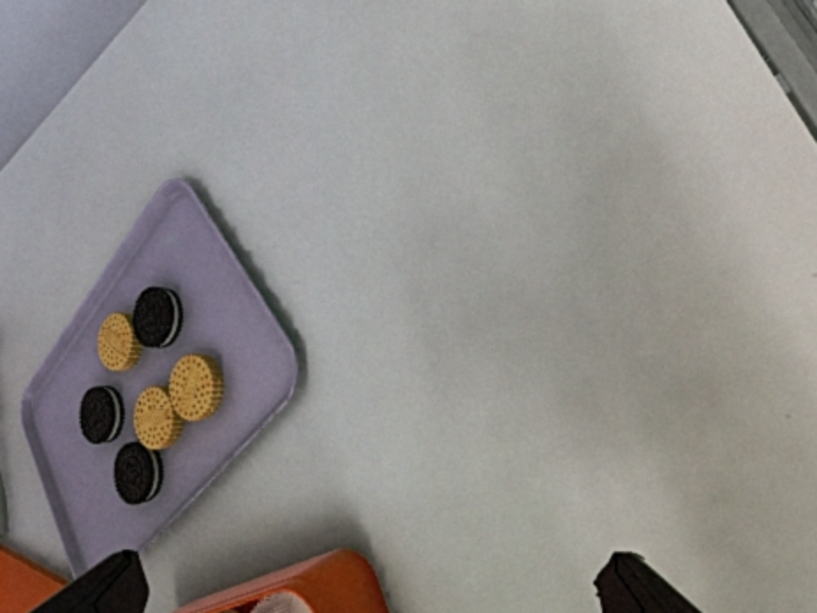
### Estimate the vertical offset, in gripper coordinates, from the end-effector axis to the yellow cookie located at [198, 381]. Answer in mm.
down: 83 mm

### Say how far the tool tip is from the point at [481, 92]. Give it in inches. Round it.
10 in

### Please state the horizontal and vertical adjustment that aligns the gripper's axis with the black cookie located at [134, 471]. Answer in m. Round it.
left: 0.21 m and down: 0.16 m

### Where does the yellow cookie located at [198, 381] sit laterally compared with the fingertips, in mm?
left: 147 mm

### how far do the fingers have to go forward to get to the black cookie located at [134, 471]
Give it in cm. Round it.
21 cm

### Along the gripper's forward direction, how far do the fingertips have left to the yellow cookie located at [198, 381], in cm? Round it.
22 cm

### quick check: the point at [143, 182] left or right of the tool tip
left

